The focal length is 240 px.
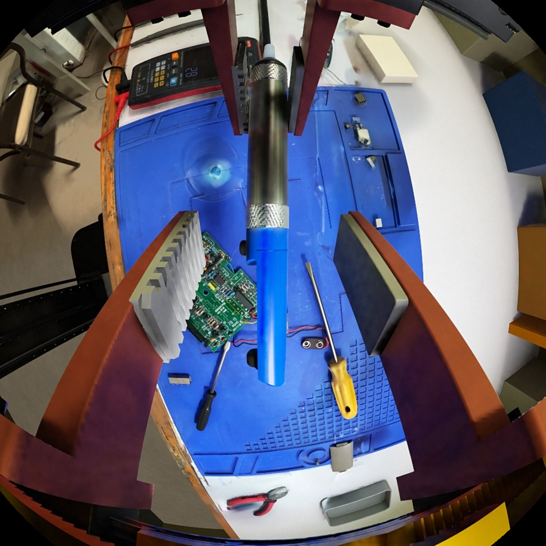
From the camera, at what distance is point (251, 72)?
90 mm

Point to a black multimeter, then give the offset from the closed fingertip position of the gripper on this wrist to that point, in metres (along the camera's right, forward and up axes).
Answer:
(174, 70), offset (-0.099, 0.090, 0.192)

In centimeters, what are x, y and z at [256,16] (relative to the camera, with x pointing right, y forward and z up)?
(-2.0, 17.6, 31.9)

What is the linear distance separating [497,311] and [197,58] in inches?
19.08

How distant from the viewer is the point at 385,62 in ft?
0.570

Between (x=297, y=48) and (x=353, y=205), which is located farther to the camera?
(x=353, y=205)

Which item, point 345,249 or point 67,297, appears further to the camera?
point 67,297

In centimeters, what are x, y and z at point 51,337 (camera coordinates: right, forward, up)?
(-58.2, 42.8, -16.9)

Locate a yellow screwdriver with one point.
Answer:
(347, 402)

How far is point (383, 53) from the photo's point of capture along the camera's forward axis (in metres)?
0.172

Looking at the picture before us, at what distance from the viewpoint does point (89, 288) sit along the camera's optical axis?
63.8 cm

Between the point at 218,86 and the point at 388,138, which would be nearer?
the point at 218,86

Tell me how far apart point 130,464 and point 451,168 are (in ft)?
1.086

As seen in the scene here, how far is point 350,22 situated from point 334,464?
0.580 meters

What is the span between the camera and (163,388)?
223 millimetres

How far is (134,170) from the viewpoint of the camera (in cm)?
19.5

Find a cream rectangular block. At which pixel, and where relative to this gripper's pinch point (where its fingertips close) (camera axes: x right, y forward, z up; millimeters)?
[391,58], offset (136, 96, 233)

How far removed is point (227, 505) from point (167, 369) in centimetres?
26.8

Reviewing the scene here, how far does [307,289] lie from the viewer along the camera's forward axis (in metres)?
0.214

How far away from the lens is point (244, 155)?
19.8 centimetres

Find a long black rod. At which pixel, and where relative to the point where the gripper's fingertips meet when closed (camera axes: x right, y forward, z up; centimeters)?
[266,30], offset (-0.6, 9.2, 25.7)
